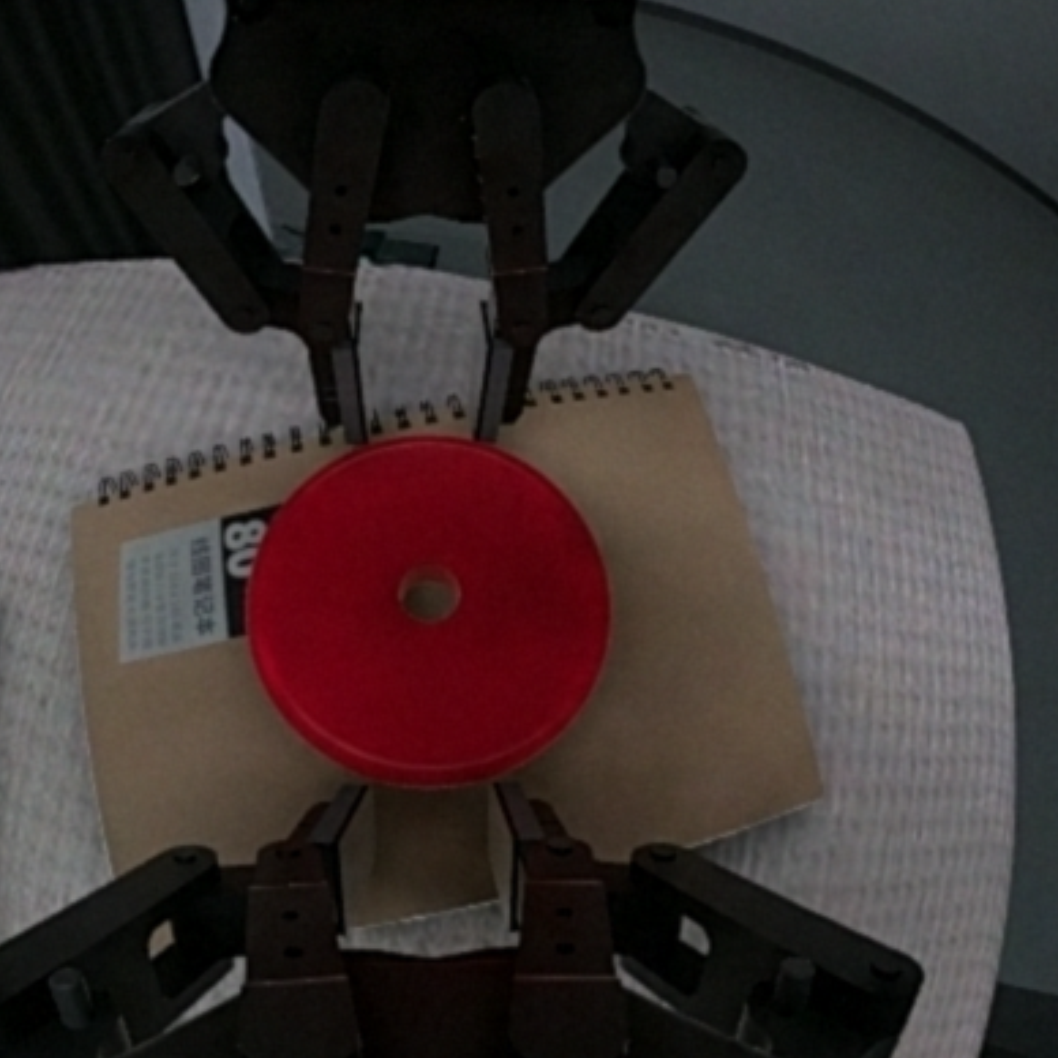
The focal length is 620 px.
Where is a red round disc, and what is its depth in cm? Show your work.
Position in the image: (366, 533)
Edges: (245, 610), (610, 610)
Span in the image = 610 - 245 = 365 px
True span: about 9.4 cm
Depth = focal length * true span / span in the image = 620 * 9.4 / 365 = 16.0 cm
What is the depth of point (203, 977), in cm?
9.3
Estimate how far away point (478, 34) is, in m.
0.074
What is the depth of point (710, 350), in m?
0.216
